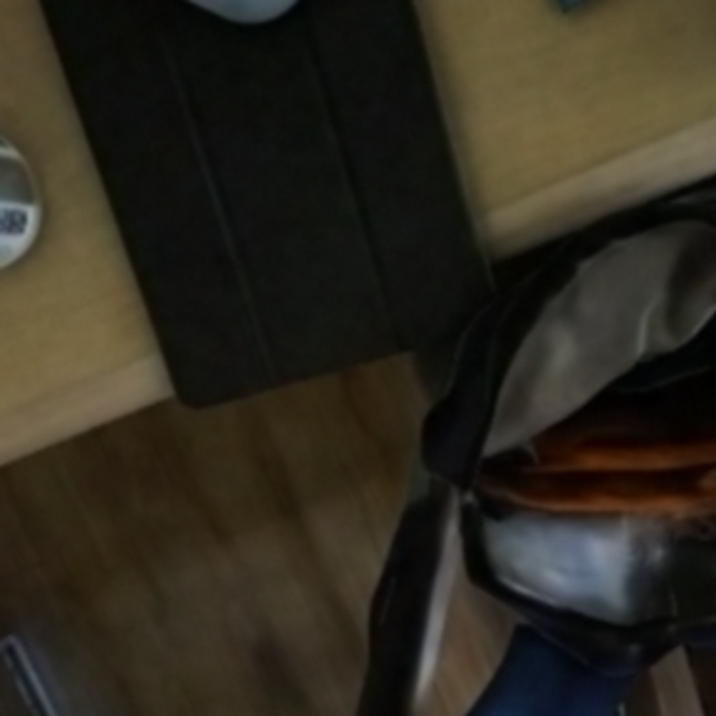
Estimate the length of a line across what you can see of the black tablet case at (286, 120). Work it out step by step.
Physical size ≈ 19.3 cm
Edges: (101, 183), (435, 71)
Apparent size = √((435 − 101)² + (183 − 71)²) = 352 px
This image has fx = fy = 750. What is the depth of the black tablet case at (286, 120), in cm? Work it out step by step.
Depth = focal length × physical size ÷ apparent size = 750 × 19.3 ÷ 352 = 41.1 cm
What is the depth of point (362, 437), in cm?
125.0
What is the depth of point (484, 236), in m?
0.41
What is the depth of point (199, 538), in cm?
132.9
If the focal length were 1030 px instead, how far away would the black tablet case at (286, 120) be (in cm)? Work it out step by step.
Depth = focal length × physical size ÷ apparent size = 1030 × 19.3 ÷ 352 = 56.5 cm
